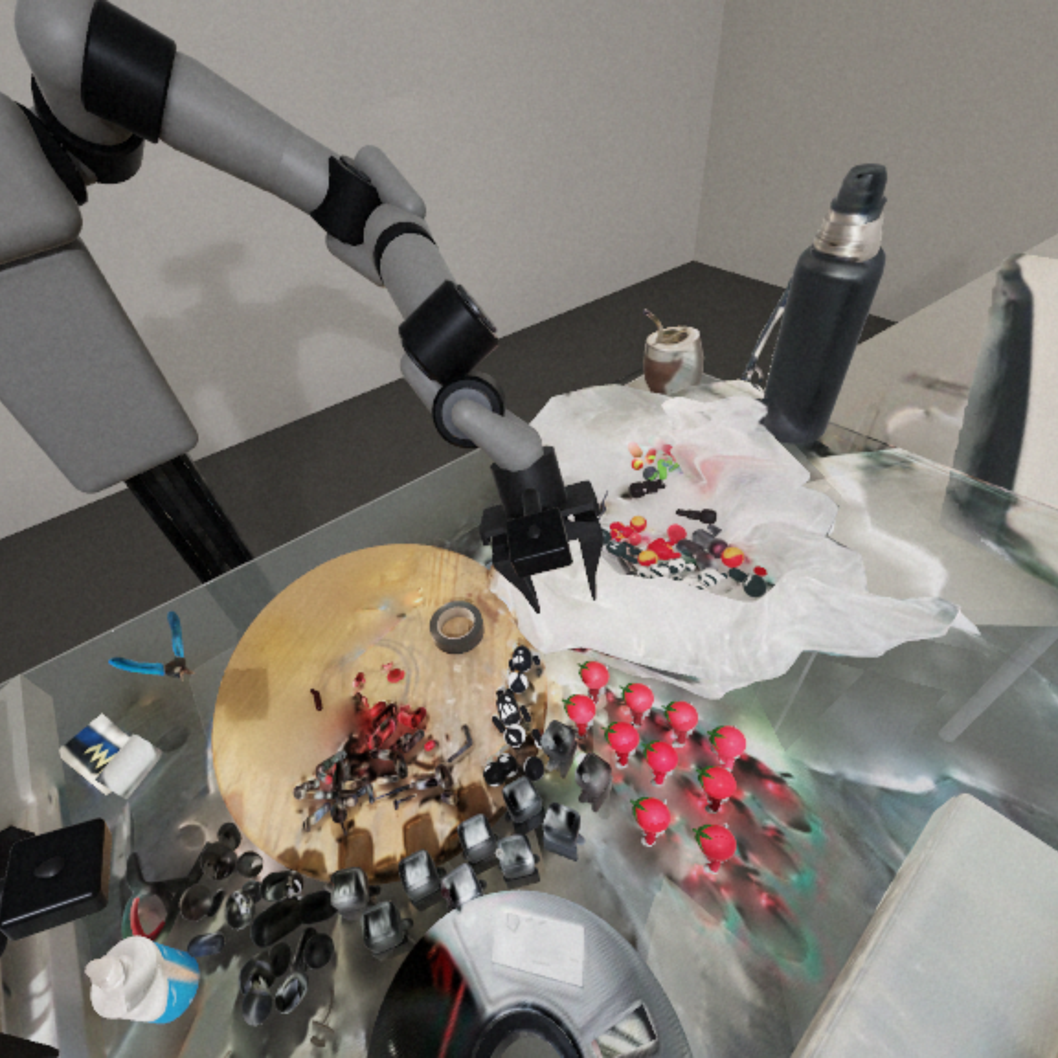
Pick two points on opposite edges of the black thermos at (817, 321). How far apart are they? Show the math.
True span ≈ 11.5 cm
Edges: (776, 306), (859, 337)
Span in pixels = sqrt((859 - 776)^2 + (337 - 306)^2) = 89 px
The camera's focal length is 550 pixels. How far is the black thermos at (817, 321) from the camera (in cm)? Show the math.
Distance from the camera = focal length * true span / span in pixels = 550 * 11.5 / 89 = 71.1 cm
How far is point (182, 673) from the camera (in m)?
0.659
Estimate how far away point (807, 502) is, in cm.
63.0
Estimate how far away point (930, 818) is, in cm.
43.4
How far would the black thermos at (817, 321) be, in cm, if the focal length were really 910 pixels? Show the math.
Distance from the camera = focal length * true span / span in pixels = 910 * 11.5 / 89 = 117.6 cm
